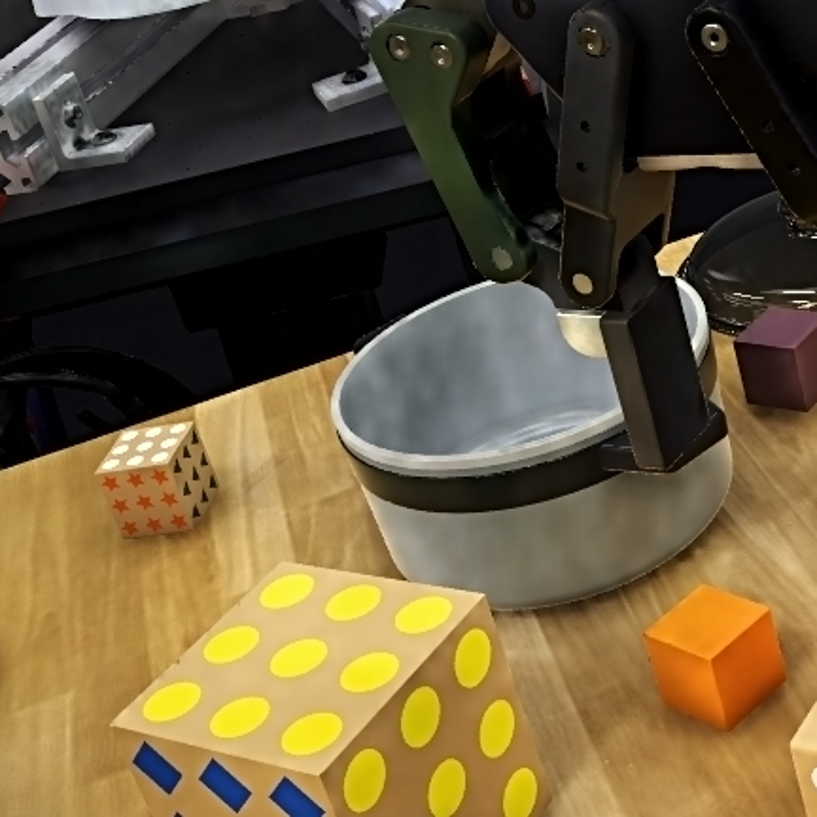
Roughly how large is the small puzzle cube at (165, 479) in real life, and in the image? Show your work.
Physical size ~ 4.2 cm
Opposite edges: (100, 489), (213, 472)
Apparent size = sqrt((213 - 100)**2 + (489 - 472)**2) = 114 px
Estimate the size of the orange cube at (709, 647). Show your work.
Physical size ~ 3.5 cm
Opposite edges: (673, 607), (760, 703)
Apparent size = sqrt((760 - 673)**2 + (703 - 607)**2) = 130 px
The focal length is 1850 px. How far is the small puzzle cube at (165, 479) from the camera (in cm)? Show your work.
Depth = focal length * physical size / apparent size = 1850 * 4.2 / 114 = 68.2 cm
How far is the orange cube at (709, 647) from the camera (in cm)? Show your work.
Depth = focal length * physical size / apparent size = 1850 * 3.5 / 130 = 49.8 cm
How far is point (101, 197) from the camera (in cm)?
84.8
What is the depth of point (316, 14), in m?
1.03
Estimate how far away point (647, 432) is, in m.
0.39
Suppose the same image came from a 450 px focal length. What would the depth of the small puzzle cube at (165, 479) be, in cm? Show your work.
Depth = focal length * physical size / apparent size = 450 * 4.2 / 114 = 16.6 cm
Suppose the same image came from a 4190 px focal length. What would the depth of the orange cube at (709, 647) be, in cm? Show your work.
Depth = focal length * physical size / apparent size = 4190 * 3.5 / 130 = 112.8 cm
